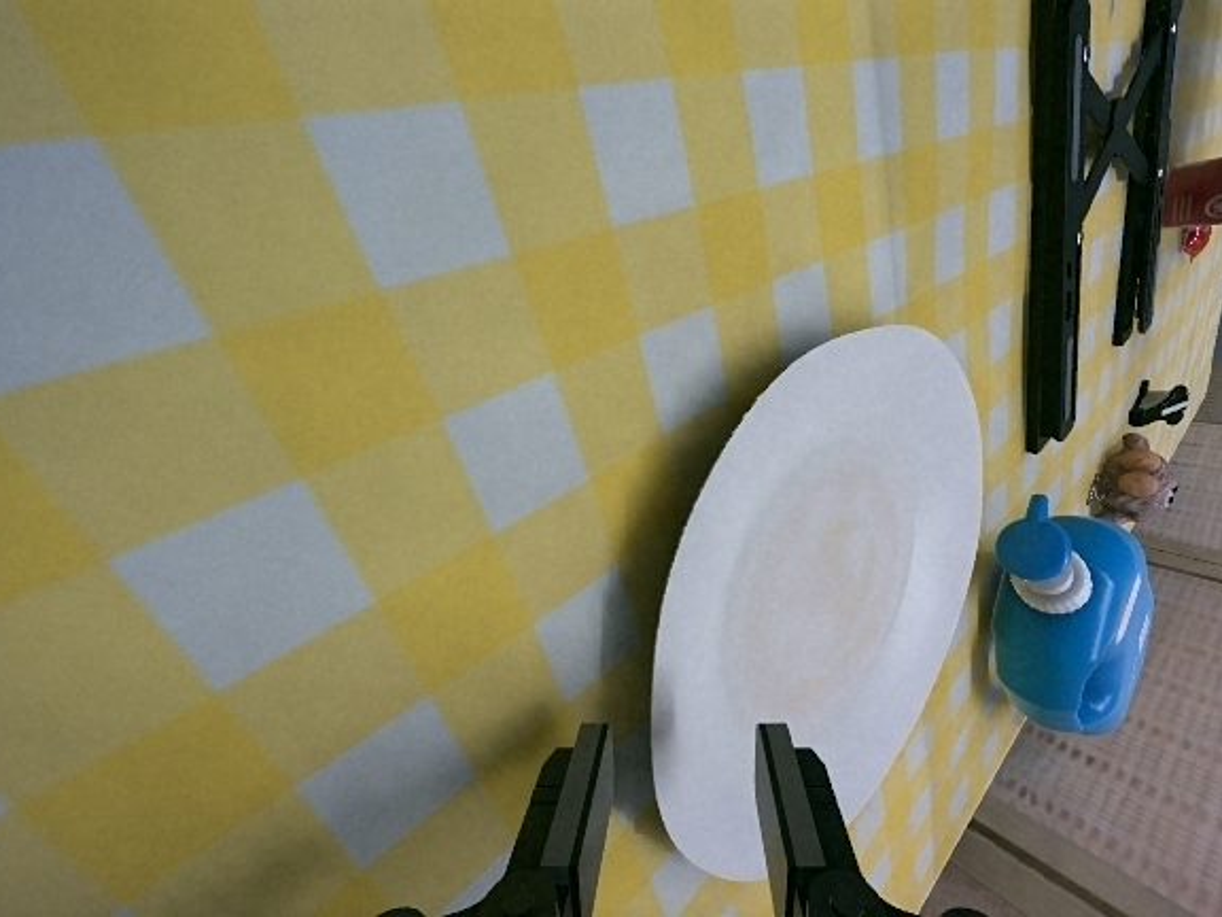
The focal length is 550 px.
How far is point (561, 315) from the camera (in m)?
0.125
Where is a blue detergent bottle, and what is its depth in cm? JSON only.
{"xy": [1025, 548], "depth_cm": 28.9}
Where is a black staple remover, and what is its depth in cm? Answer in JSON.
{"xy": [1140, 410], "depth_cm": 53.2}
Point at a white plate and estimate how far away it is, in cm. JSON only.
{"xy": [849, 574], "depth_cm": 22.7}
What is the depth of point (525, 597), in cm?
13.1
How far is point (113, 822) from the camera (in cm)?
8.9
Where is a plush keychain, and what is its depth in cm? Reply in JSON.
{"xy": [1144, 478], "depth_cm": 46.9}
